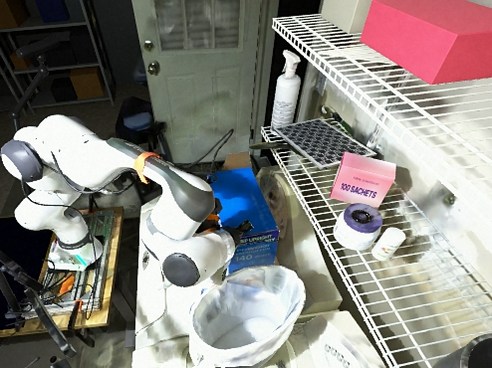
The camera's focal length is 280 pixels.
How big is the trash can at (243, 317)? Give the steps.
Actual size ~ 34.6 cm
Edges: (194, 367), (291, 270)
Size in the image = sqrt((291 - 194)**2 + (367 - 270)**2) = 137 px
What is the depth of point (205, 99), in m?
2.224
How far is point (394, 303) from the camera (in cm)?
100.5
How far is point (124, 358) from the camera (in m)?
1.710
